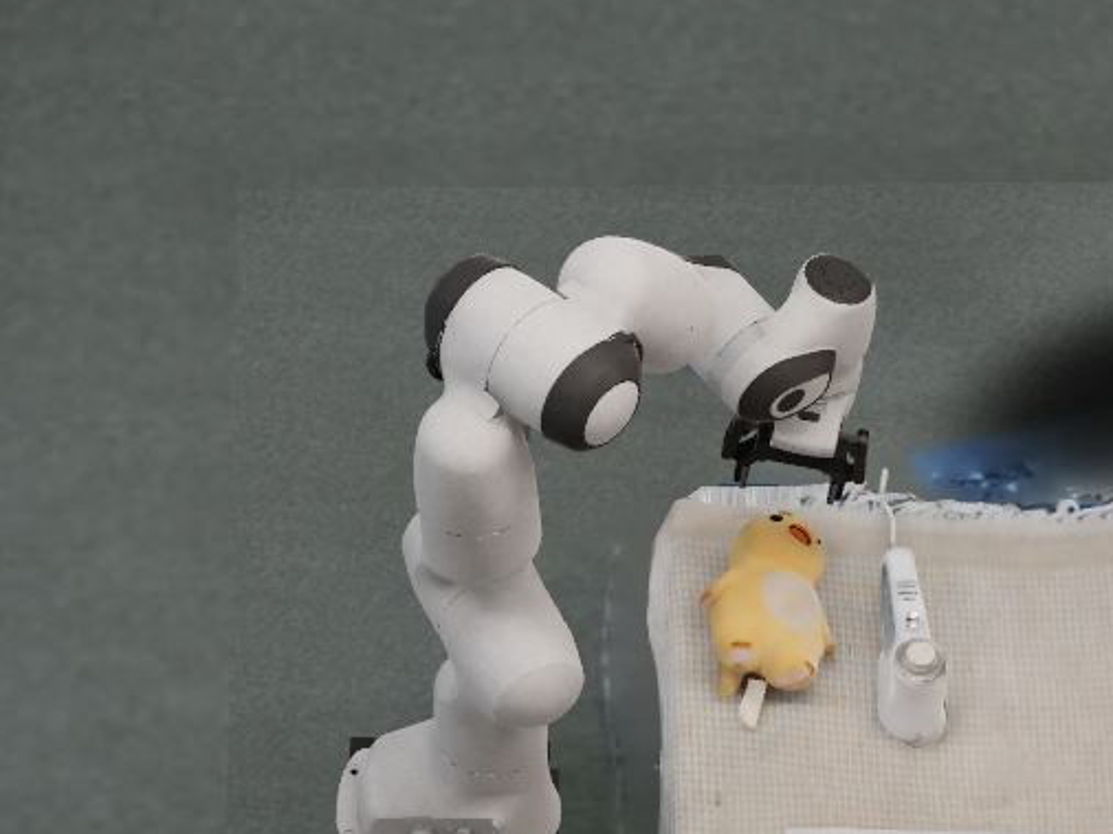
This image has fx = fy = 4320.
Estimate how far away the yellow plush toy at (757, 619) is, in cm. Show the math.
Physical size ≈ 11.9 cm
Opposite edges: (710, 629), (822, 607)
Size in the image = √((822 - 710)² + (629 - 607)²) = 114 px
Distance from the camera = focal length · physical size / size in the image = 4320 · 11.9 / 114 = 450.9 cm
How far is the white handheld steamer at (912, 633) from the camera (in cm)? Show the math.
Physical size ≈ 20.4 cm
Opposite edges: (912, 552), (912, 745)
Size in the image = 745 - 552 = 193 px
Distance from the camera = focal length · physical size / size in the image = 4320 · 20.4 / 193 = 456.6 cm
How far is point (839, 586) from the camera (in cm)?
456.1
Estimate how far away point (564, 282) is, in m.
3.88
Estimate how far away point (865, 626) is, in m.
4.53
